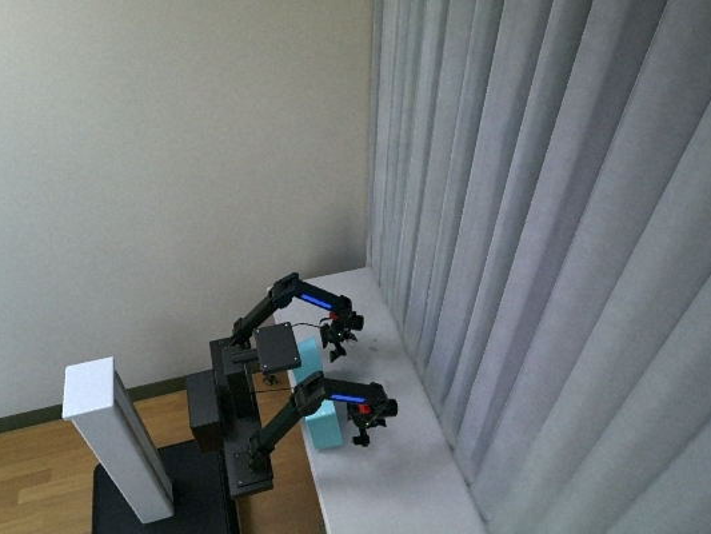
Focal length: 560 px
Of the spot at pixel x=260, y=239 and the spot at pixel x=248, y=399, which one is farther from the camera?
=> the spot at pixel x=260, y=239
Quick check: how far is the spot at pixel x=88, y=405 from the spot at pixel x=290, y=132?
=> 1.17 m
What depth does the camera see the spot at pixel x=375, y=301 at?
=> 2.52 m
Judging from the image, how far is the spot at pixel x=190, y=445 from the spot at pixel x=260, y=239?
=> 0.99 m
